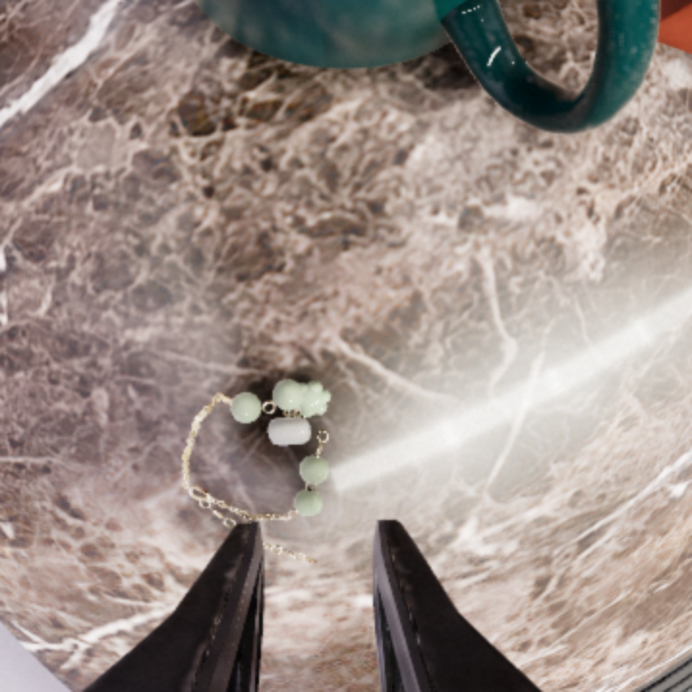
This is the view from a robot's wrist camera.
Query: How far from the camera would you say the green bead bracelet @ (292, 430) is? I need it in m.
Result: 0.113 m.
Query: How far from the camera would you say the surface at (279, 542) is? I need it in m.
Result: 0.131 m.
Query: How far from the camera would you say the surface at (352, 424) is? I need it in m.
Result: 0.121 m.
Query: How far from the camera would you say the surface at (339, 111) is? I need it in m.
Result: 0.099 m.
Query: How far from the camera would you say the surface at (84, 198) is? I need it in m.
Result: 0.102 m.
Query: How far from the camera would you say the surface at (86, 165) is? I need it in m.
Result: 0.099 m.
